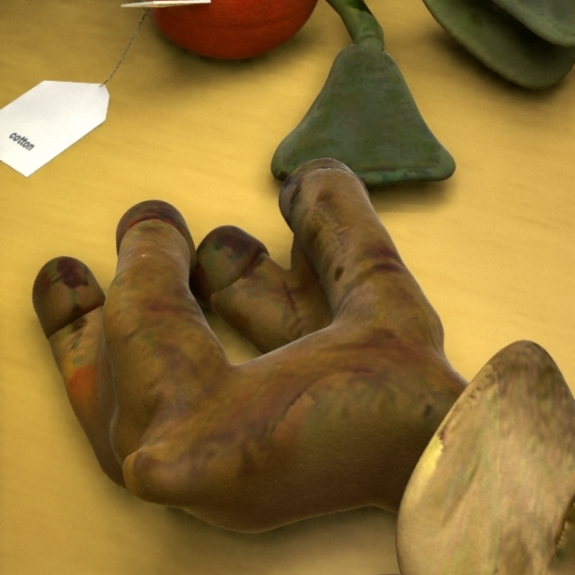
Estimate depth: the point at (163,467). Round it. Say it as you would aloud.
thirty-two centimetres

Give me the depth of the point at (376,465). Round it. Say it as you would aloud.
thirty-four centimetres

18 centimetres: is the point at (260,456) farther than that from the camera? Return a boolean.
true

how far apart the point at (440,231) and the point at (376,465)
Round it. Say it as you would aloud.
thirteen centimetres

